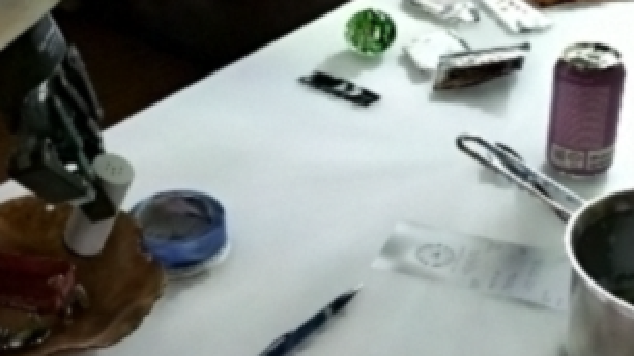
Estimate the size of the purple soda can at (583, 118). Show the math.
Physical size ≈ 13.0 cm
Edges: (576, 175), (593, 43)
Apparent size = √((593 - 576)² + (175 - 43)²) = 133 px
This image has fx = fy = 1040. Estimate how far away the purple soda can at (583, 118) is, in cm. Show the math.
Distance = focal length · physical size / apparent size = 1040 · 13.0 / 133 = 101.7 cm
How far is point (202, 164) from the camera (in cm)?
111.3
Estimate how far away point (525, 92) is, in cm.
119.0
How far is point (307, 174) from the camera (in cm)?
107.8
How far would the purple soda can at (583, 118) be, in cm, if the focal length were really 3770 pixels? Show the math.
Distance = focal length · physical size / apparent size = 3770 · 13.0 / 133 = 368.5 cm
